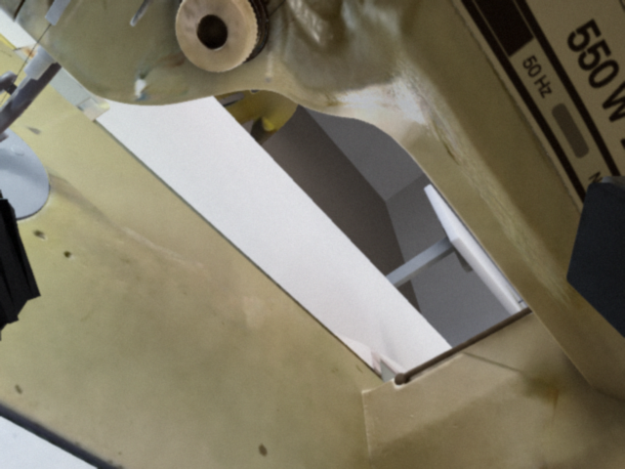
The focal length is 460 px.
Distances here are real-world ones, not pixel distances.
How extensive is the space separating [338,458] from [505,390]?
10.5cm

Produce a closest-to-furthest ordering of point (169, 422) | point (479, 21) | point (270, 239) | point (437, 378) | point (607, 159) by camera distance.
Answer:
1. point (479, 21)
2. point (607, 159)
3. point (169, 422)
4. point (437, 378)
5. point (270, 239)

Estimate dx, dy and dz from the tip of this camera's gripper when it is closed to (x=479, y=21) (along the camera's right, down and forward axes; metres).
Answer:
(0.047, -0.059, 0.046)

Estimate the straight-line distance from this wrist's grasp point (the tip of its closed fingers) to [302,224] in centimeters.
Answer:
37.6

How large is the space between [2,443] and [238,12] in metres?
0.141

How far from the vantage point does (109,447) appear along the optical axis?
16.3 cm

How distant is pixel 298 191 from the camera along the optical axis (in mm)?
509

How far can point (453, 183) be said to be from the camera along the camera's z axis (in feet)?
0.546

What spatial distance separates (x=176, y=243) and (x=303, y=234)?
0.617 feet

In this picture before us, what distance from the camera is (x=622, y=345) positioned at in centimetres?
19.2

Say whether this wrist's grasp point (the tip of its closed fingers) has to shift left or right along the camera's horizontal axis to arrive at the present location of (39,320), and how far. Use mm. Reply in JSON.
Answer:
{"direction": "left", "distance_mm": 99}

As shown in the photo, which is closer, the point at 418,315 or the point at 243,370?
the point at 243,370

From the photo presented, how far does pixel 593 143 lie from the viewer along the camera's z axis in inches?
5.76

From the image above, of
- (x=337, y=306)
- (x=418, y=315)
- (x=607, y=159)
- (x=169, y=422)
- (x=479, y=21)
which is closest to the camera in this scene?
(x=479, y=21)

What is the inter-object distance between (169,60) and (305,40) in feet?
0.144

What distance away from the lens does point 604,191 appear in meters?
0.073

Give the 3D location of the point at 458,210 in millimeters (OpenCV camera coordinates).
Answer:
(57, -9, 180)

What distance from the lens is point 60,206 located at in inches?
8.33

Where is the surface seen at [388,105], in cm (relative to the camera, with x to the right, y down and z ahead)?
(2.4, -4.1, 14.8)

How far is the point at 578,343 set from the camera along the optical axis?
0.204 m

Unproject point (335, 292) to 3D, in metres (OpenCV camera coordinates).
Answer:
(0.021, 0.053, 0.421)

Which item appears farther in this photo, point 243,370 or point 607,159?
point 243,370

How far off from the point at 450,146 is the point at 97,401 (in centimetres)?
15.5

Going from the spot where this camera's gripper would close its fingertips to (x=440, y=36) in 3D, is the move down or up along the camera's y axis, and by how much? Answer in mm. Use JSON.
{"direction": "up", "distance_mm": 56}

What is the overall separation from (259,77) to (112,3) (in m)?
0.048

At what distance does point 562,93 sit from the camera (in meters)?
0.138

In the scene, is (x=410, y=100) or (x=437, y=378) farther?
(x=437, y=378)
